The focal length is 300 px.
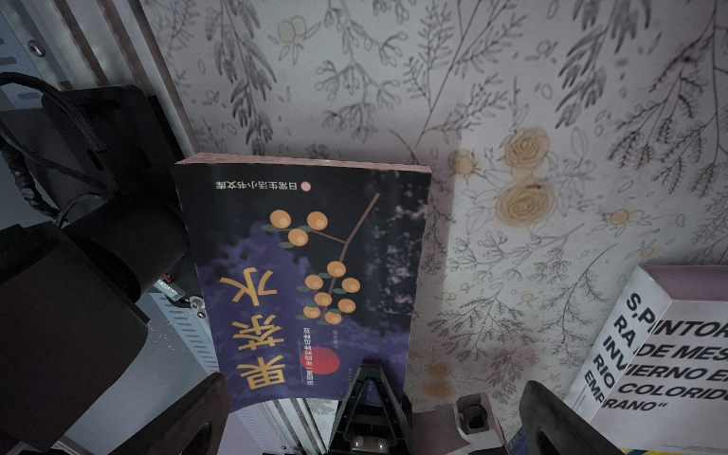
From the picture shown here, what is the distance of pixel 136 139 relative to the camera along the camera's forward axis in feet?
0.655

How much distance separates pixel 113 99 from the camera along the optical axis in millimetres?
186

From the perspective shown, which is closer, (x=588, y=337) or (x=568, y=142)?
(x=568, y=142)

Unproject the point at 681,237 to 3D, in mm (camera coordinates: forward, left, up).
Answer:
(211, -225, -7)

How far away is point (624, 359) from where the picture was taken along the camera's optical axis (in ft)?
0.791

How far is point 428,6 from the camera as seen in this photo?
15.6 centimetres

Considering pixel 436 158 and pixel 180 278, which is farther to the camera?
pixel 180 278

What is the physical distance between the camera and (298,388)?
25.1 centimetres

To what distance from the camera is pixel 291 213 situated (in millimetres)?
180

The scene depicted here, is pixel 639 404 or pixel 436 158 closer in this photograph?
pixel 436 158

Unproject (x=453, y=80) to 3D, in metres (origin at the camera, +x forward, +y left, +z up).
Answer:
(0.174, -0.052, 0.086)

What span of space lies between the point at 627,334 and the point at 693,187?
12.0 cm

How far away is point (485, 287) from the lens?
0.260 metres

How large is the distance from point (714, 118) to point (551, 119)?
0.282 feet

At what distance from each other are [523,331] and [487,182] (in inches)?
6.56

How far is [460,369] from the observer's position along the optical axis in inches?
13.07

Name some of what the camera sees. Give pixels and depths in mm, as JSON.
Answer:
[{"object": "dark purple book", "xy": [285, 266], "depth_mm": 198}]

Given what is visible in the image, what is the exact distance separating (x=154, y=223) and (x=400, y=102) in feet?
0.609
